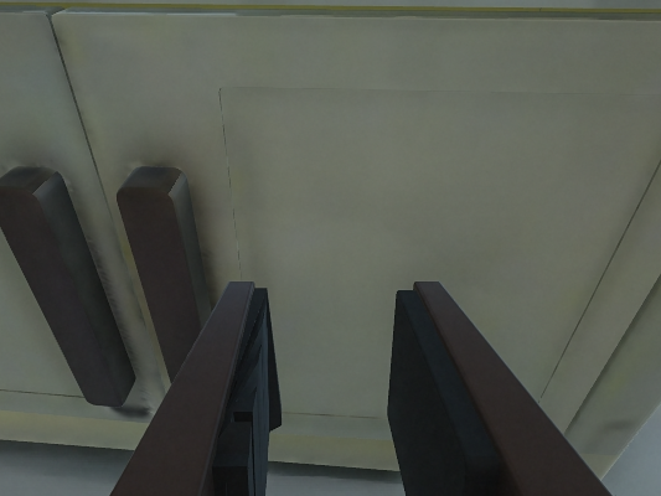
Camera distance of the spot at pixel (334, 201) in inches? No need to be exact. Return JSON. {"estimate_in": 4}
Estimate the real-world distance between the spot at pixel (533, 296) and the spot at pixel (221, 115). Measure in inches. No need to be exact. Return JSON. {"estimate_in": 3}
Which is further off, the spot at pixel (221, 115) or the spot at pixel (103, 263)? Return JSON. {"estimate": "spot at pixel (103, 263)"}
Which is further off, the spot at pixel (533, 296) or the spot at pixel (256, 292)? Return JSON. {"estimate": "spot at pixel (533, 296)"}
